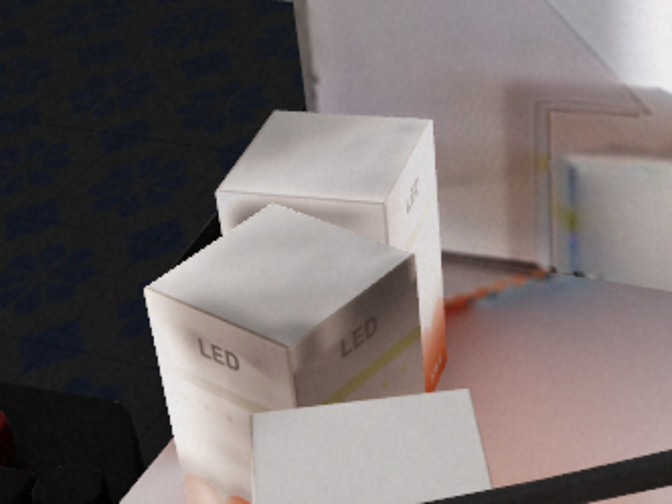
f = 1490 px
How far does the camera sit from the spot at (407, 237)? 420 millimetres from the camera.
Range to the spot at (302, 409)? 325 millimetres.
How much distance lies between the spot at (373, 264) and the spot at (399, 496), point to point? That's roughly 87 millimetres.
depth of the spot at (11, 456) The spot at (11, 456) sits about 1129 millimetres away.
